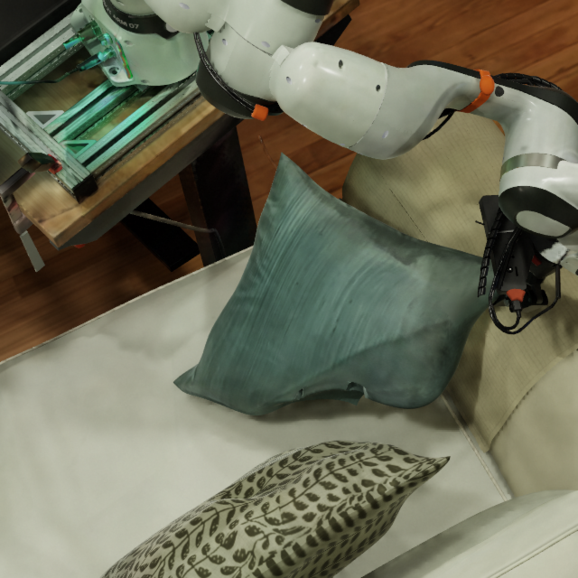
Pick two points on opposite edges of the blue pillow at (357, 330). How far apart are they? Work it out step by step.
Actual span ≈ 33.8 cm
Opposite edges: (241, 276), (453, 376)
Span in pixels = sqrt((453 - 241)^2 + (376 - 276)^2) = 234 px
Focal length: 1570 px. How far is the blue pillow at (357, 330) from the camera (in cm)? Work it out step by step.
Distance from the camera = focal length * actual span / span in pixels = 1570 * 33.8 / 234 = 226.8 cm
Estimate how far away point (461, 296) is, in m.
2.18
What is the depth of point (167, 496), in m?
2.30
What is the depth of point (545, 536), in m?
1.83
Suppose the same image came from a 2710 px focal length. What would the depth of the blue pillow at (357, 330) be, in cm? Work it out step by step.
Distance from the camera = focal length * actual span / span in pixels = 2710 * 33.8 / 234 = 391.4 cm
